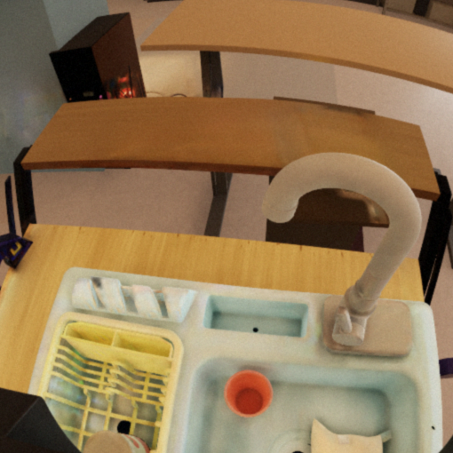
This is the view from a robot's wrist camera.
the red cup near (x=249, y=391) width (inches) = 1.6
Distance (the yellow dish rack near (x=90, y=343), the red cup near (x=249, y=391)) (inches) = 6.4
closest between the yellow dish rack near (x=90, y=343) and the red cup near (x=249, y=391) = yellow dish rack
